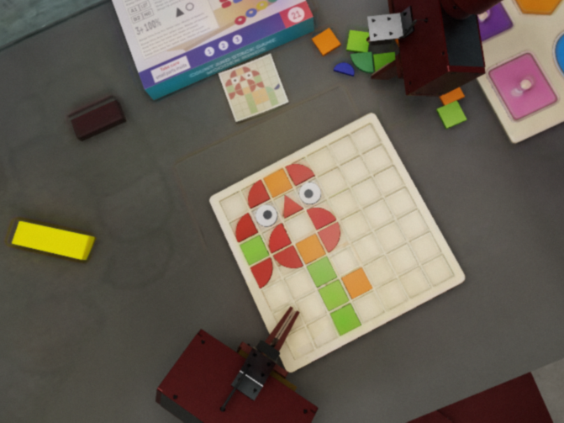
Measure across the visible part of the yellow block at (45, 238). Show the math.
Actual span ≈ 9.4 cm
Edge pixels: (15, 232), (91, 249)
Span in pixels = √((91 − 15)² + (249 − 232)²) = 78 px
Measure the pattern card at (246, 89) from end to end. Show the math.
Actual span ≈ 6.9 cm
Edge pixels: (226, 97), (279, 77)
Span in pixels = √((279 − 226)² + (97 − 77)²) = 57 px
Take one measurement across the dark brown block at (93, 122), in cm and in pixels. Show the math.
Actual span ≈ 6.4 cm
Edge pixels: (74, 131), (122, 110)
Span in pixels = √((122 − 74)² + (131 − 110)²) = 52 px
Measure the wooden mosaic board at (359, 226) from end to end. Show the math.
Actual span ≈ 22.2 cm
Edge pixels: (248, 286), (420, 195)
Span in pixels = √((420 − 248)² + (286 − 195)²) = 195 px
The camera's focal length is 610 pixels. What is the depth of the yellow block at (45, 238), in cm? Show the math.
Distance = focal length × actual span ÷ span in pixels = 610 × 9.4 ÷ 78 = 73.5 cm
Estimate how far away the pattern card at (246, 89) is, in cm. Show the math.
Distance = focal length × actual span ÷ span in pixels = 610 × 6.9 ÷ 57 = 73.8 cm
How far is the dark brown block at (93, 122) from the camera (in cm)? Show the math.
Distance = focal length × actual span ÷ span in pixels = 610 × 6.4 ÷ 52 = 75.1 cm
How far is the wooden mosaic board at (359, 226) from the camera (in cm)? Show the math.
Distance = focal length × actual span ÷ span in pixels = 610 × 22.2 ÷ 195 = 69.4 cm
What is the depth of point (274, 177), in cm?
71.5
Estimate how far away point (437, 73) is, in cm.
57.1
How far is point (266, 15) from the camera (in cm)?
72.9
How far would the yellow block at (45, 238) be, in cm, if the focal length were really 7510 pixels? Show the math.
Distance = focal length × actual span ÷ span in pixels = 7510 × 9.4 ÷ 78 = 905.1 cm
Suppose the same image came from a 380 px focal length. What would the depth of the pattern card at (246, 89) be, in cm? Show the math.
Distance = focal length × actual span ÷ span in pixels = 380 × 6.9 ÷ 57 = 46.0 cm
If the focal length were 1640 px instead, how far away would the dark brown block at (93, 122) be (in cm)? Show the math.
Distance = focal length × actual span ÷ span in pixels = 1640 × 6.4 ÷ 52 = 201.8 cm
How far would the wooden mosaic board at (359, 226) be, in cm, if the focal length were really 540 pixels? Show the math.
Distance = focal length × actual span ÷ span in pixels = 540 × 22.2 ÷ 195 = 61.5 cm
